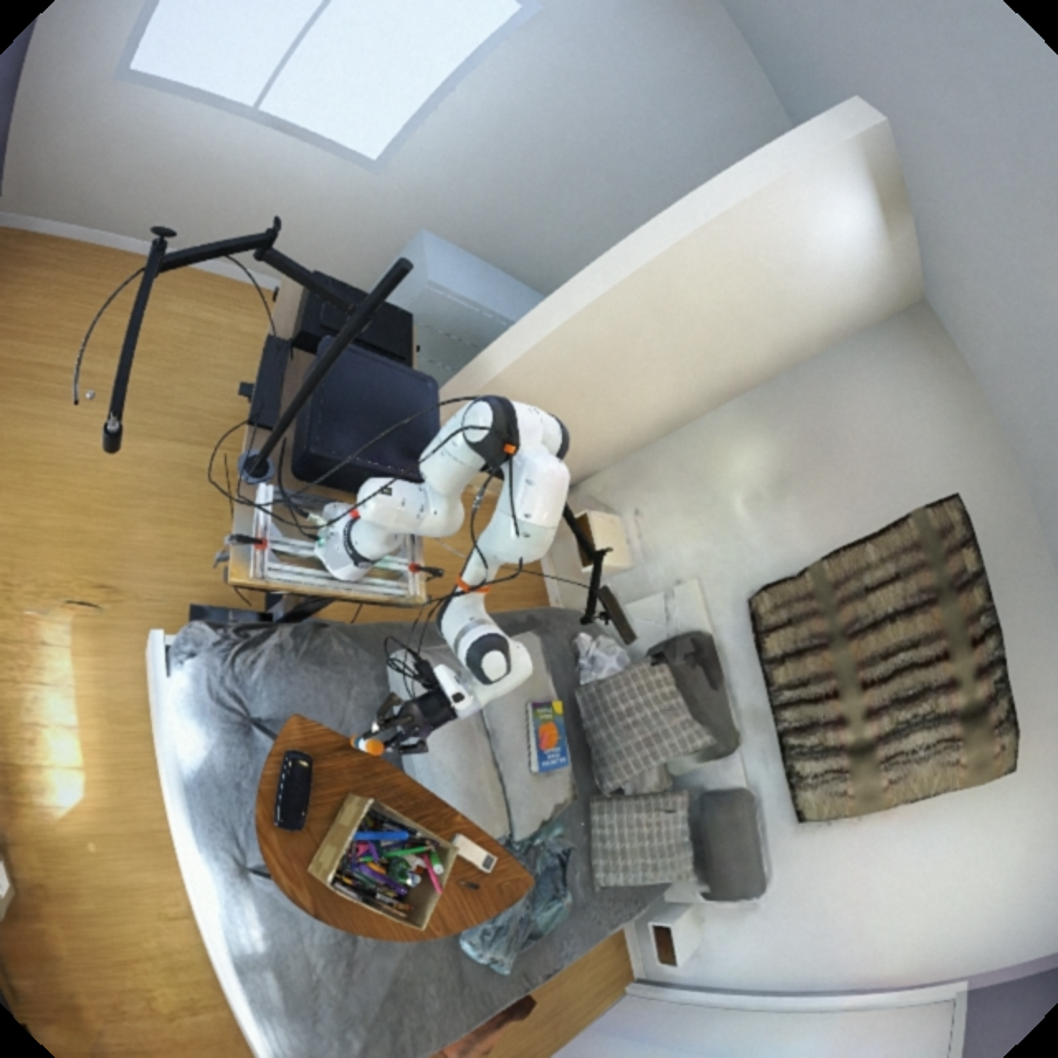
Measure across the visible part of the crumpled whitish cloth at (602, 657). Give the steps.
Actual size ≈ 23.6 cm
Edge pixels: (578, 658), (629, 656)
Size in the image = √((629 - 578)² + (658 - 656)²) = 51 px
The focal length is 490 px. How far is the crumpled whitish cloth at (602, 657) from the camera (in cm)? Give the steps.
Depth = focal length · actual size / size in the image = 490 · 23.6 / 51 = 226.7 cm
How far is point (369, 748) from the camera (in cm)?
79.8
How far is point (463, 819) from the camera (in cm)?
100.4
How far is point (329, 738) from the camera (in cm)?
87.3
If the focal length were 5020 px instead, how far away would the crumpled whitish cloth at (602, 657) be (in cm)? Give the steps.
Depth = focal length · actual size / size in the image = 5020 · 23.6 / 51 = 2323.0 cm
